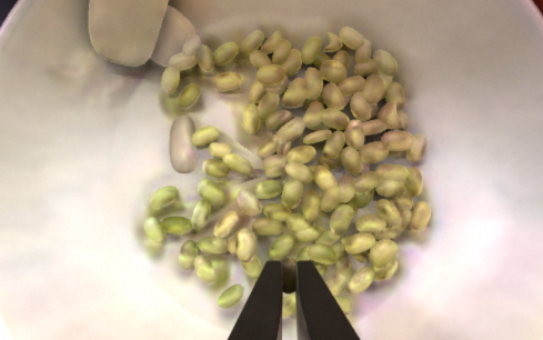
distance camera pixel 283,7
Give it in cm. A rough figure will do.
Pixel 283,7 sits about 14 cm away.

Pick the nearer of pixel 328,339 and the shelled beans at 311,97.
Pixel 328,339, by the look of it.

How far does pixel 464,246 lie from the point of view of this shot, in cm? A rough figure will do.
About 13 cm.

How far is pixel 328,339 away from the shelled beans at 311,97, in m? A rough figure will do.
Looks like 0.09 m.

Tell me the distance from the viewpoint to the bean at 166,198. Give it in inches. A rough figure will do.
5 in.

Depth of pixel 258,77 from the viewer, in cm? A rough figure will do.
Maybe 14 cm.

